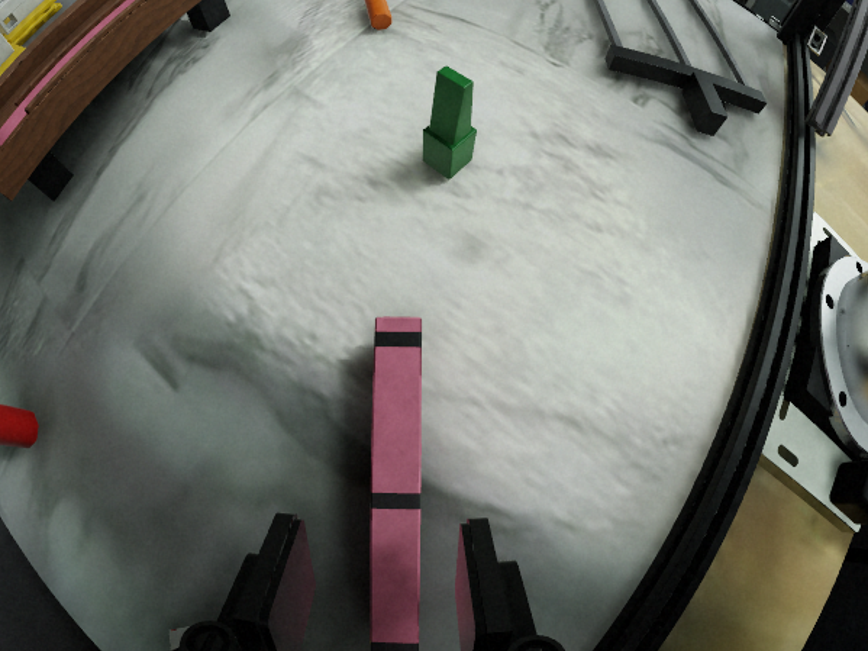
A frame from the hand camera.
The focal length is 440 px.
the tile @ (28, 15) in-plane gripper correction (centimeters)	26.6 left, 25.7 up
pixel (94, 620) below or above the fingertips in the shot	below
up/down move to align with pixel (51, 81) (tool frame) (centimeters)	17.4 up
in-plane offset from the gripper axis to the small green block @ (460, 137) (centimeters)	3.1 right, 12.9 up
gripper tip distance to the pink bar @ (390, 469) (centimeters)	4.0
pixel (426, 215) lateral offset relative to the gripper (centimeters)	1.5 right
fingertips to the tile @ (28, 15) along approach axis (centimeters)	11.7
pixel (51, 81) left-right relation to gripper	left
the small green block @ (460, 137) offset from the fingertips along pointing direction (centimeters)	11.8
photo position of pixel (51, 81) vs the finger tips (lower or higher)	higher
